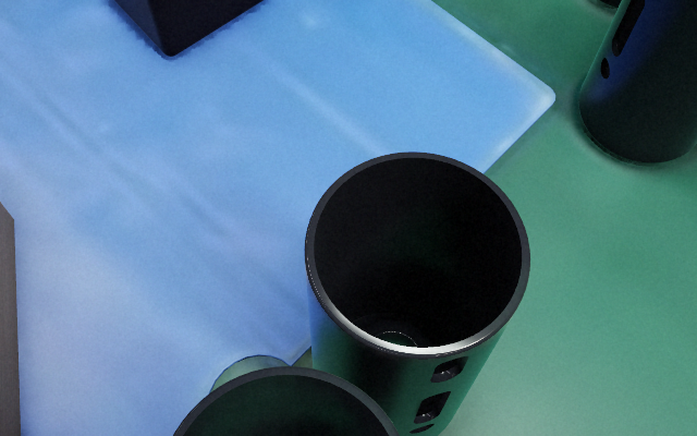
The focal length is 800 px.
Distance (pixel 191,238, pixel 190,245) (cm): 0.3
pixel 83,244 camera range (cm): 30.3
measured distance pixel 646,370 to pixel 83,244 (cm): 21.2
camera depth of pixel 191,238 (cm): 30.5
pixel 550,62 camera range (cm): 34.8
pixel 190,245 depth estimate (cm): 30.4
